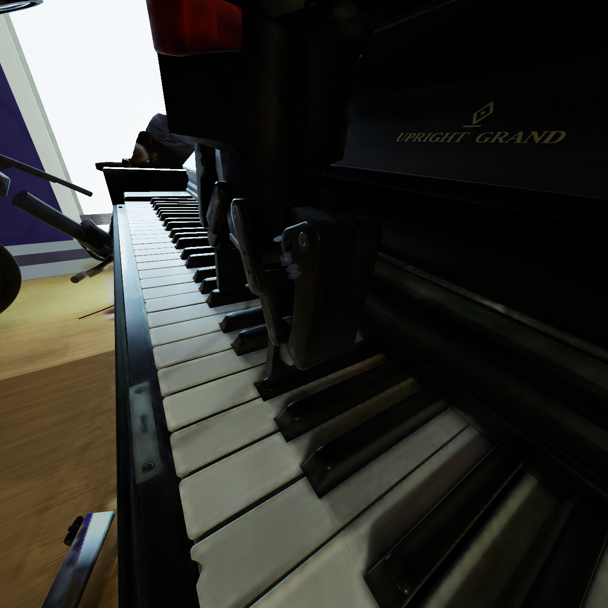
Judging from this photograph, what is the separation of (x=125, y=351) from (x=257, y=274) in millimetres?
156

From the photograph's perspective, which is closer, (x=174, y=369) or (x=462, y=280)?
(x=462, y=280)

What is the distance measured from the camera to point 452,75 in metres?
0.207

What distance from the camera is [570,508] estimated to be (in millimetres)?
104

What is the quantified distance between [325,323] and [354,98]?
0.317m

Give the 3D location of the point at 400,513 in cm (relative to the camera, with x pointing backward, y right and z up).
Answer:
(-10.4, 3.9, -8.5)

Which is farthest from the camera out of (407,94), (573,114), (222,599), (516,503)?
(407,94)

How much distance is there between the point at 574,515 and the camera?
0.100m

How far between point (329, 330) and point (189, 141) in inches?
63.35

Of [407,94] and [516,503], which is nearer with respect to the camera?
[516,503]

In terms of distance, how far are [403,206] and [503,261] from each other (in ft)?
0.251

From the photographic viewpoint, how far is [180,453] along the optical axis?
4.57 inches

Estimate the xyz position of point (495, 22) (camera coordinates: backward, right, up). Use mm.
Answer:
(-169, 126, 186)

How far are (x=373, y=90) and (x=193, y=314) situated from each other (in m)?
0.291

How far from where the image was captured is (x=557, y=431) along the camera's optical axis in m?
0.115

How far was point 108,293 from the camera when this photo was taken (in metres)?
1.684

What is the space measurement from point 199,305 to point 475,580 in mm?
225

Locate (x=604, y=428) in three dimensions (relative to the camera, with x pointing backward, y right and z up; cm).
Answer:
(-10.5, 12.3, -5.1)

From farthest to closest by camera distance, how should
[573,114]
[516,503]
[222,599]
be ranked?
[573,114], [516,503], [222,599]

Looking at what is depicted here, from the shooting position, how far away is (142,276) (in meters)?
0.266

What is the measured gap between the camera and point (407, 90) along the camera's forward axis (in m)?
0.240

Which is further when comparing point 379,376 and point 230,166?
point 379,376

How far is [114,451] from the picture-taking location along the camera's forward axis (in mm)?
837
